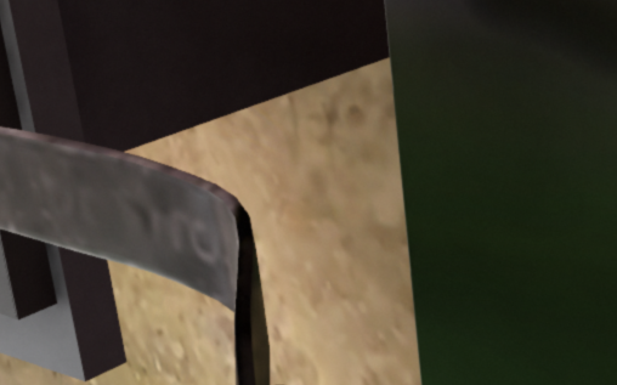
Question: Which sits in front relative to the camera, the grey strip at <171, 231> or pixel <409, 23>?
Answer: the grey strip at <171, 231>

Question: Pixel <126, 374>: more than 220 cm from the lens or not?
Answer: nope

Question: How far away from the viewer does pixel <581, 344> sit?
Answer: about 32.7 cm

